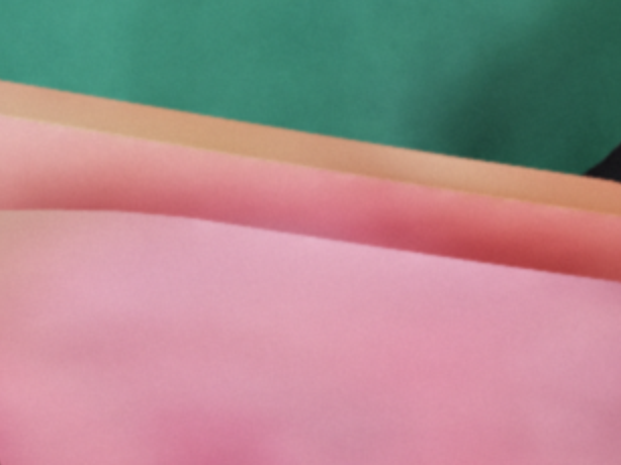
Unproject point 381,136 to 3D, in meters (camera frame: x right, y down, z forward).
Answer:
(0.011, -0.015, 0.149)

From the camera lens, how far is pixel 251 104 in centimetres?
14.9

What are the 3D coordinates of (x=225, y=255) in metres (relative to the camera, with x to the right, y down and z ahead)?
(-0.006, 0.002, 0.066)

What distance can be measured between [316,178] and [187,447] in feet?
0.108

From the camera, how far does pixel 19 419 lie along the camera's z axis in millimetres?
81

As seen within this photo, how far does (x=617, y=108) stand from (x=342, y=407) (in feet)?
0.255

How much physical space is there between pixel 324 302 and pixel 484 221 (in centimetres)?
1.4

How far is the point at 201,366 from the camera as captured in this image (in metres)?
0.080

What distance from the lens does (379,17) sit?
0.446 feet

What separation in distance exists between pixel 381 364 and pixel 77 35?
0.294 feet

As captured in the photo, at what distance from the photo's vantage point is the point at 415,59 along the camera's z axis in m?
0.139

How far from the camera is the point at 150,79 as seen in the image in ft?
0.490

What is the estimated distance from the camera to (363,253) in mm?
64

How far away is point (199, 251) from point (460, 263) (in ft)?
0.059

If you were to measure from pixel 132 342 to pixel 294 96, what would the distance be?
0.254 ft

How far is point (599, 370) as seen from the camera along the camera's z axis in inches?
3.02

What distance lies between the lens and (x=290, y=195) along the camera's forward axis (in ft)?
0.228

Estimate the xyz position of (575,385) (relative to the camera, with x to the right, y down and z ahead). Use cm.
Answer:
(2.3, 1.3, 7.9)
